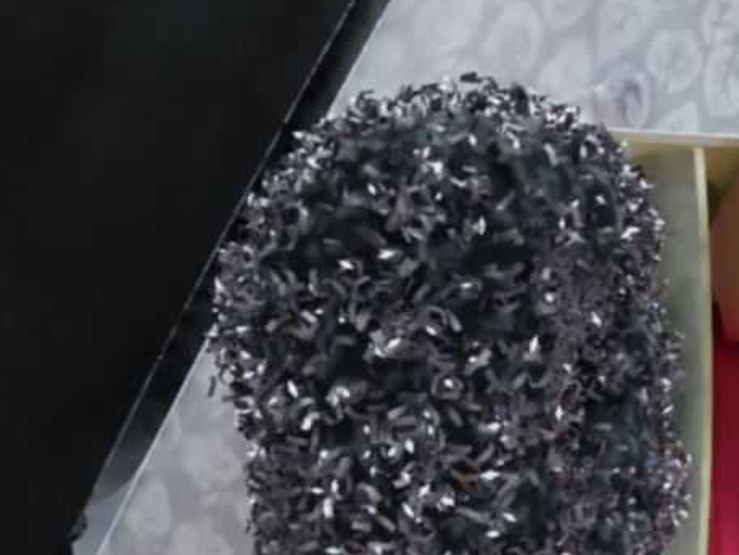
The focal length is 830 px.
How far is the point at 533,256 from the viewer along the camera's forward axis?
74 millimetres

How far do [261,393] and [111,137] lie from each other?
1.046ft

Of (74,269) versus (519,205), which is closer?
(519,205)

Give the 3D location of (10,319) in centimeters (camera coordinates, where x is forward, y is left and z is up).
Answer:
(36.4, 16.8, -1.9)

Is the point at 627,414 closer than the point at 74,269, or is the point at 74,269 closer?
the point at 627,414

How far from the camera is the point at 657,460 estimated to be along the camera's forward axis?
0.099 metres

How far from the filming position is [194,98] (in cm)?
37.1

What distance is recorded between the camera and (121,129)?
369 mm

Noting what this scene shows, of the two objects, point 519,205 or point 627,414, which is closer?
point 519,205

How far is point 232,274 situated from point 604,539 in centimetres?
5.0

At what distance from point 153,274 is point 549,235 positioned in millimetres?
314

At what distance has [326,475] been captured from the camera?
70 millimetres

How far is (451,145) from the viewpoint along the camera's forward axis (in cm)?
7.9

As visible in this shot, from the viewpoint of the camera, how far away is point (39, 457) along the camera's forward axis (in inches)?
14.31

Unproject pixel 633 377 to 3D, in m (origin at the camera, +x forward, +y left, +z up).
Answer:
(0.105, -0.035, -0.013)

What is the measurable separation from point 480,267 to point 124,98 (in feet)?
1.089

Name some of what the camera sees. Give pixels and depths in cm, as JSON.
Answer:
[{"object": "steel wool scourer", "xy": [482, 288], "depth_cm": 7.1}]

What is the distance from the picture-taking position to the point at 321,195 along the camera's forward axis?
0.261 ft
